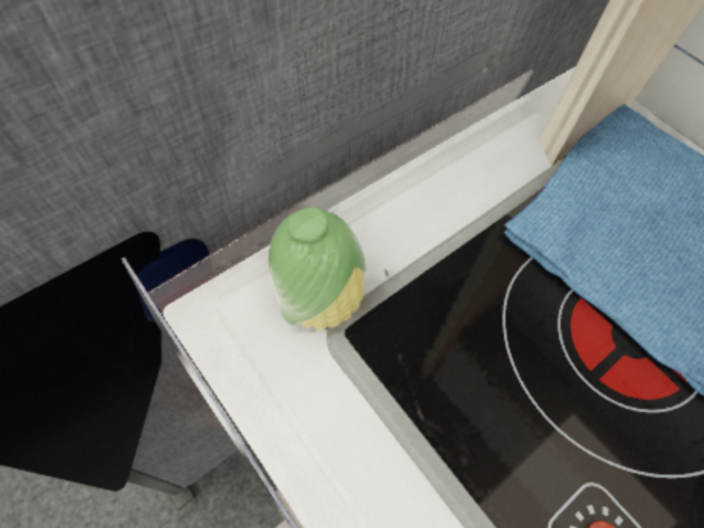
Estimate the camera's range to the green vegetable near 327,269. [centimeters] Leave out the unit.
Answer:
17.2
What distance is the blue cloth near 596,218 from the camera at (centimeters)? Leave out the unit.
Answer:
22.9
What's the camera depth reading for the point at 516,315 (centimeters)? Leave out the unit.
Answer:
20.7
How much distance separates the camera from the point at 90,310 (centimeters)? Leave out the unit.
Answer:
29.6
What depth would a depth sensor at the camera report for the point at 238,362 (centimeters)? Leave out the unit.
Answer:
19.7
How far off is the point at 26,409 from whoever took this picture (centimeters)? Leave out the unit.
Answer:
32.7
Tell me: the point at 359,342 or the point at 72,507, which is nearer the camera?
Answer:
point at 359,342
